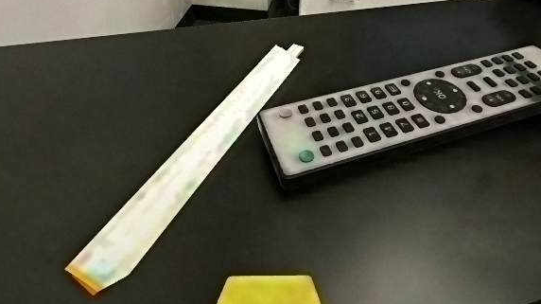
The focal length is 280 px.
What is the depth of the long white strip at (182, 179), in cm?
16.9
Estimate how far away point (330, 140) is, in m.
0.146
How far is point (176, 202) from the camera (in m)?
0.144
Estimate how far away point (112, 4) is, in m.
1.133
